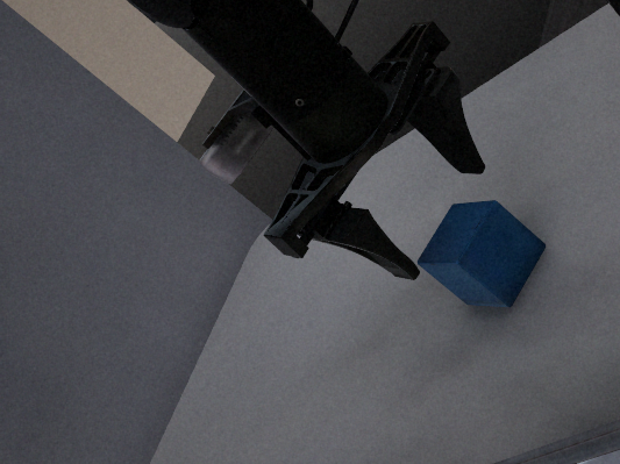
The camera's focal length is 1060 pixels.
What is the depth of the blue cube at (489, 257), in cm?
70.3
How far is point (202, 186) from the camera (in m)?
1.140
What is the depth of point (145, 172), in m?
1.096
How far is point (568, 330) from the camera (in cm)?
60.5
